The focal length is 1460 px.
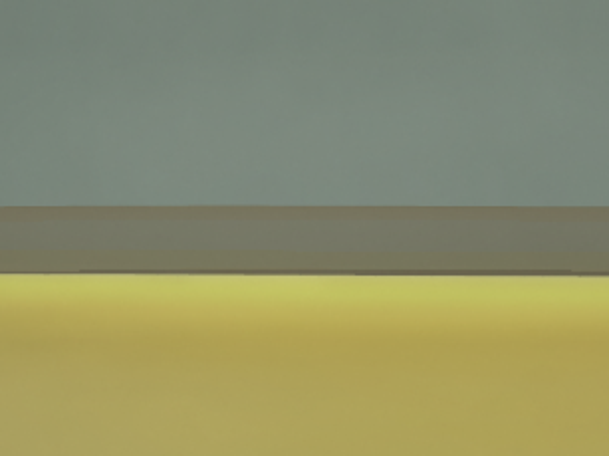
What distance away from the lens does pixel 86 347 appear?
9.5 cm

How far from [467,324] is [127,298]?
0.073ft

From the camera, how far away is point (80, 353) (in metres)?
0.095

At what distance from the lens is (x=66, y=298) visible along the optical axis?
0.316ft

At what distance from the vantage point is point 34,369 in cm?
9.5

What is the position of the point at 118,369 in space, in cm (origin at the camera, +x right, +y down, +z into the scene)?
(-1.2, 0.9, 9.5)

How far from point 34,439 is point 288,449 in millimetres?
16

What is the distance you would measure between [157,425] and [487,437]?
0.021m

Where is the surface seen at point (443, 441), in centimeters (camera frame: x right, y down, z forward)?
(0.9, 1.4, 9.4)

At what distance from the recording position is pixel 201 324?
95 millimetres

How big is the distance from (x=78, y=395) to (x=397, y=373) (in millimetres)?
21

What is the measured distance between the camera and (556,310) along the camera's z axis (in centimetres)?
9.6

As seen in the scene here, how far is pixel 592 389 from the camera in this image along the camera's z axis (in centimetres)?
9.4

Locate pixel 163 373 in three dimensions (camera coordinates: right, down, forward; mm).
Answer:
(-9, 9, 95)

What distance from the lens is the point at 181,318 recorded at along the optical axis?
0.096 m

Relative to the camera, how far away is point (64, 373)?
95mm
